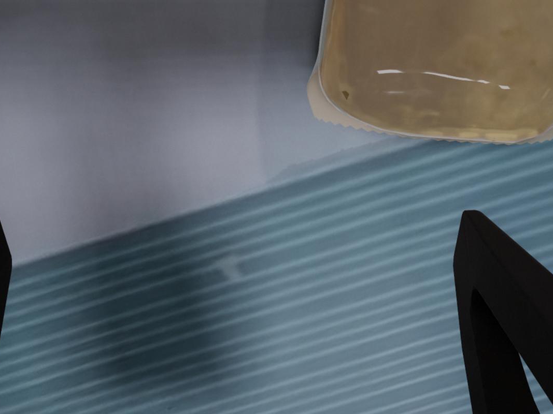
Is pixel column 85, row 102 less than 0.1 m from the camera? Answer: No.
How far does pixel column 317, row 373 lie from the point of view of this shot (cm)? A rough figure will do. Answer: 23
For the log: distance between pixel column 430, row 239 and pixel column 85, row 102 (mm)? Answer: 99
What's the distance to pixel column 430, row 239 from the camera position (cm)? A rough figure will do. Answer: 22
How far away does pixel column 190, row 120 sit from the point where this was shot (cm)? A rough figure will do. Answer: 21
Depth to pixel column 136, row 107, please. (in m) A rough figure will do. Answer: 0.20
